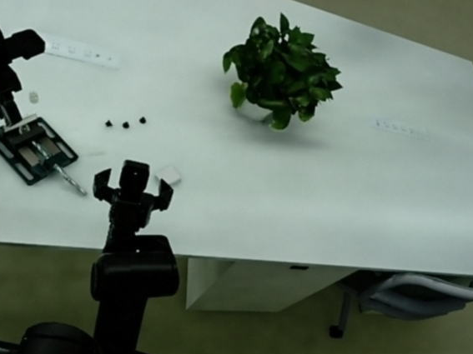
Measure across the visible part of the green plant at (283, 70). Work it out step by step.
Physical span ≈ 33.8 cm
Opposite edges: (242, 116), (313, 38)
Apparent span = sqrt((313 - 242)^2 + (116 - 38)^2) = 105 px
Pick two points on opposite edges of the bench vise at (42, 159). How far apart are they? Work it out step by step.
Physical span ≈ 14.3 cm
Opposite edges: (21, 179), (64, 140)
Apparent span = sqrt((64 - 21)^2 + (179 - 140)^2) = 58 px
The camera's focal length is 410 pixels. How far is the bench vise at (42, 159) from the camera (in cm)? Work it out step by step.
Distance from the camera = focal length * physical span / apparent span = 410 * 14.3 / 58 = 101.1 cm
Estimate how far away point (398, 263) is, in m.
1.351
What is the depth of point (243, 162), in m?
1.282
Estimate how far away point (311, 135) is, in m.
1.456
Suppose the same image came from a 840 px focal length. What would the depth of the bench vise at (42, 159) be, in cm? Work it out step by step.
Distance from the camera = focal length * physical span / apparent span = 840 * 14.3 / 58 = 207.1 cm
